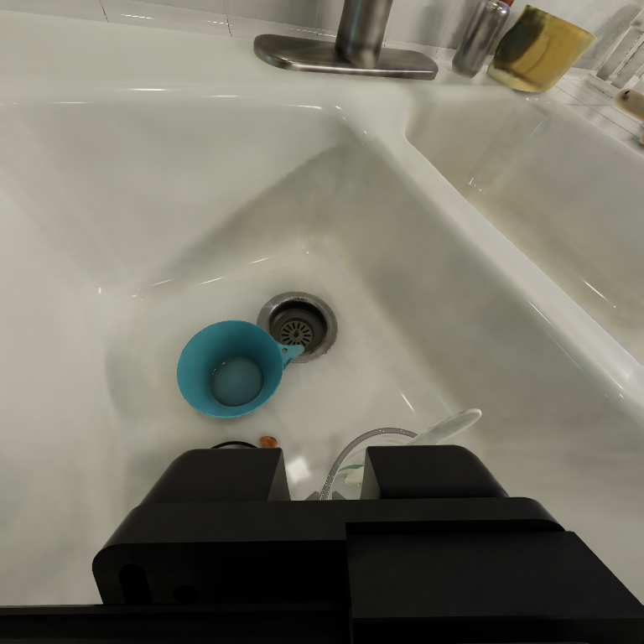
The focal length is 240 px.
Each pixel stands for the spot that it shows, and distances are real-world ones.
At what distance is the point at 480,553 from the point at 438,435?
4.69 inches

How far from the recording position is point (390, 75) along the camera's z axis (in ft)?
0.984

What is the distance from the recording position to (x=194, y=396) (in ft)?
0.725

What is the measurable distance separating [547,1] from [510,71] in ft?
0.568

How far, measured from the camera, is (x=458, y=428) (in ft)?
0.411

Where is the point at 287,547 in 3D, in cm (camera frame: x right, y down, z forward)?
(-0.4, 2.7, 2.9)

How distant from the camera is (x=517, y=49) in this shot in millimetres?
362

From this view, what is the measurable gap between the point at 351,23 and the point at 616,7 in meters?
0.695

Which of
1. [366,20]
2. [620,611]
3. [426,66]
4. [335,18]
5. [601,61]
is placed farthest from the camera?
[601,61]

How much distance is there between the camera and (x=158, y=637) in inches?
1.05

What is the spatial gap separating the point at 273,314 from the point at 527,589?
34.3 cm

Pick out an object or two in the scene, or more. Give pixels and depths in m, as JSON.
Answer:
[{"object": "yellow caddy", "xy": [531, 61], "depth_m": 0.363}, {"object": "white plastic utensil", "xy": [436, 435], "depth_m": 0.133}, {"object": "teal cup", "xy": [216, 377], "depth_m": 0.279}]

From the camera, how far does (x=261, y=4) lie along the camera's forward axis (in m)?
0.258

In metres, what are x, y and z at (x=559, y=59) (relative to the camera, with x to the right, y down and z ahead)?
(0.368, -0.407, 0.373)

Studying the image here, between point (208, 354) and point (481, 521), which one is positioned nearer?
point (481, 521)

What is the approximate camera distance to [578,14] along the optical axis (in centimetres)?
45.9

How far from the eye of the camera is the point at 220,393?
272 mm

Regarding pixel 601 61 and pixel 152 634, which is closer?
pixel 152 634
